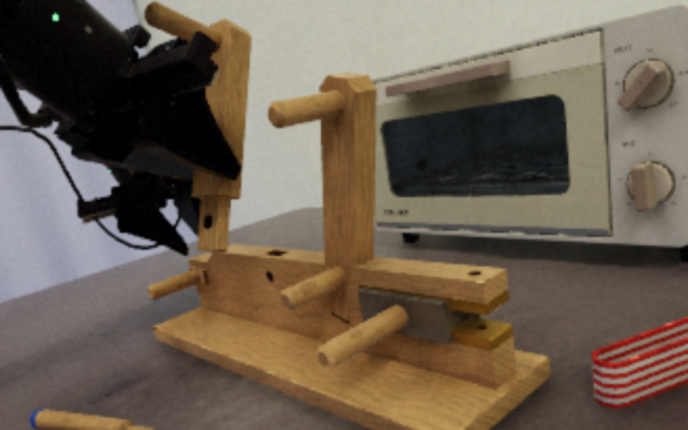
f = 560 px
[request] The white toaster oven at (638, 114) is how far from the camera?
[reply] 17 inches
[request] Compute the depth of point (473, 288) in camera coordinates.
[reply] 12 inches
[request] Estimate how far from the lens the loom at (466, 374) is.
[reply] 12 inches
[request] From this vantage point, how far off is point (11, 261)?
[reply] 57 inches
